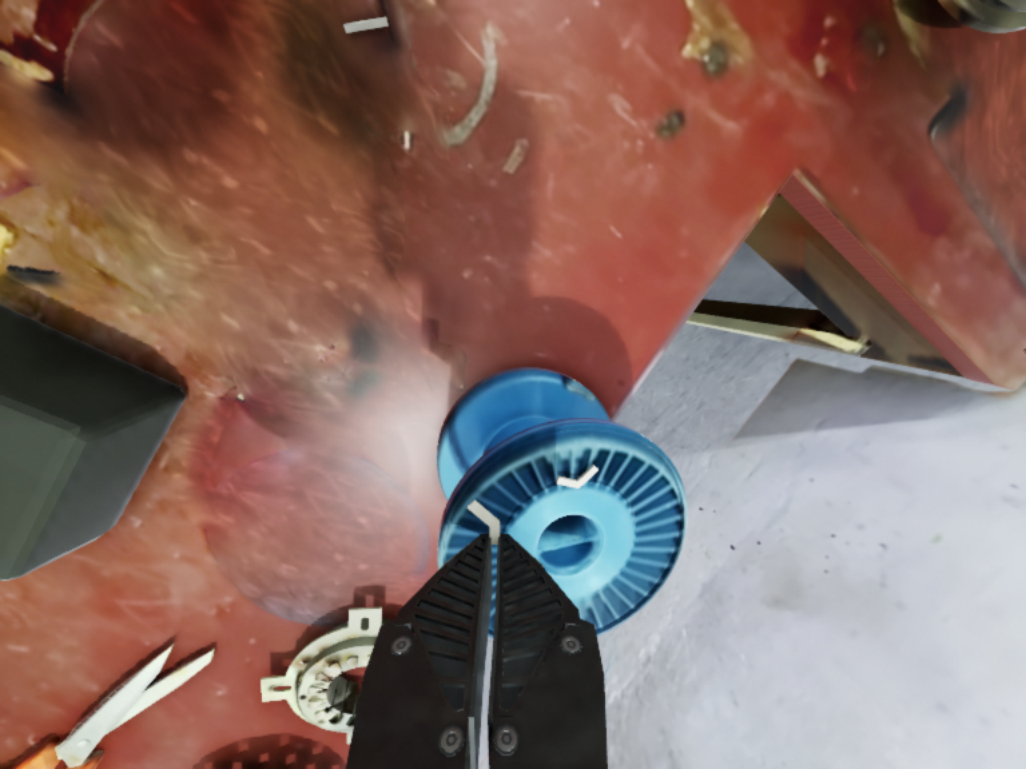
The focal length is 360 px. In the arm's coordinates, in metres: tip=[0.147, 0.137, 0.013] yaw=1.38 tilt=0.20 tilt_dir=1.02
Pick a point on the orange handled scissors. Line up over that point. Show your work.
Orange handled scissors: pixel (134, 702)
Where the gripper would land: (488, 527)
Error right in the image: about -0.252 m
Error up in the image: about -0.183 m
Image right, in the arm's axes = (cos(yaw), sin(yaw)) = (cos(1.38), sin(1.38)) = (0.190, 0.982)
Image up, in the arm's axes = (-sin(yaw), cos(yaw)) = (-0.982, 0.190)
Move = error right * image right + error up * image up = -0.252 * (0.190, 0.982) + (-0.183) * (-0.982, 0.190) = (0.132, -0.282) m
New position = tip + move = (0.147, 0.137) + (0.132, -0.282) = (0.279, -0.145) m
Length of the move = sqrt(0.132^2 + (-0.282)^2) = 0.311 m
Already lined up (within 0.02 m)? 0.311 >= 0.02, so no
